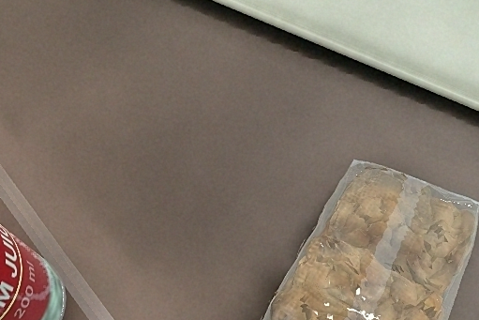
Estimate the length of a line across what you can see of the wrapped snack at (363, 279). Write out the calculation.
Physical size ≈ 6.6 cm
Edge pixels: (297, 254), (449, 312)
Size in the image = √((449 - 297)² + (312 - 254)²) = 163 px
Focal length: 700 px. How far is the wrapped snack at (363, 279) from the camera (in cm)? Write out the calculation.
Depth = focal length · physical size / size in the image = 700 · 6.6 / 163 = 28.3 cm
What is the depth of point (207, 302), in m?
0.325
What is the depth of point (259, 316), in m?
0.325
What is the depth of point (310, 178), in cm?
34.5
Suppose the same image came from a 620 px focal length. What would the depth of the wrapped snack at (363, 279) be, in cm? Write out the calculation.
Depth = focal length · physical size / size in the image = 620 · 6.6 / 163 = 25.1 cm
